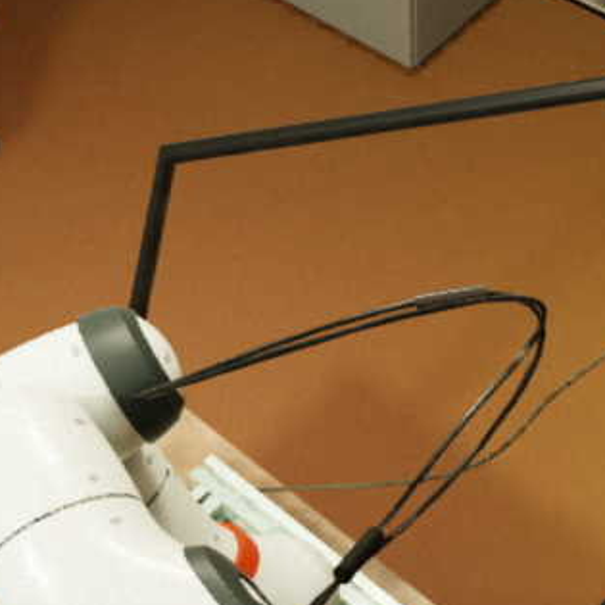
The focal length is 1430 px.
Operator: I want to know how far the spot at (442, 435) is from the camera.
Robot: 2.71 m.
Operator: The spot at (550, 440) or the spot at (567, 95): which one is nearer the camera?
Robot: The spot at (567, 95).
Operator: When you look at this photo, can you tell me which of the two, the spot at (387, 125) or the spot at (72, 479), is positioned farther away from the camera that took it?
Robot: The spot at (387, 125).
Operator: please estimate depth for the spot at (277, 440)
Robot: 2.73 m.
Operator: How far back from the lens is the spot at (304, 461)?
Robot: 2.69 m.
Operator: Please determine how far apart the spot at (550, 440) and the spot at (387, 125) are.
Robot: 1.26 m.
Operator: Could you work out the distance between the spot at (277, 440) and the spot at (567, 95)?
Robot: 1.37 m.
